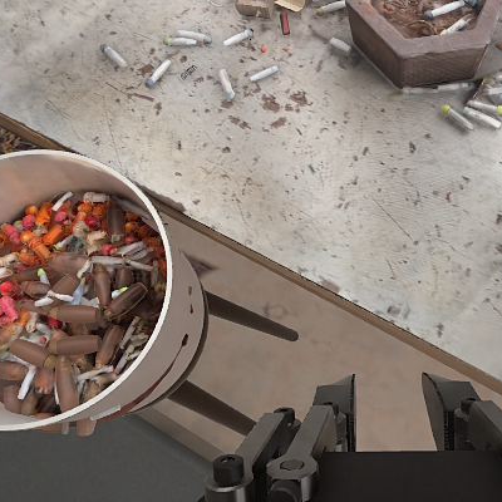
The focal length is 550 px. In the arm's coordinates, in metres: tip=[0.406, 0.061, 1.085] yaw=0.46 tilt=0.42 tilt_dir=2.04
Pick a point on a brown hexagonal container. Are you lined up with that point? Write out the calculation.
Brown hexagonal container: at (402, 42)
Going straight down, the gripper lands at: (372, 432)
Gap right in the image: about 0.024 m
Gap up in the image: about 0.233 m
Image right, in the arm's axes = (cos(yaw), sin(yaw)) = (cos(0.46), sin(0.46)) = (0.896, 0.444)
Image up, in the arm's axes = (-sin(yaw), cos(yaw)) = (-0.444, 0.896)
Move = gap right * image right + gap up * image up = 0.024 * (0.896, 0.444) + 0.233 * (-0.444, 0.896) = (-0.082, 0.219) m
New position = tip + move = (0.406, 0.061) + (-0.082, 0.219) = (0.324, 0.280) m
Distance to move = sqrt((-0.082)^2 + 0.219^2) = 0.234 m
Lined up (within 0.02 m)? 0.234 >= 0.02, so no
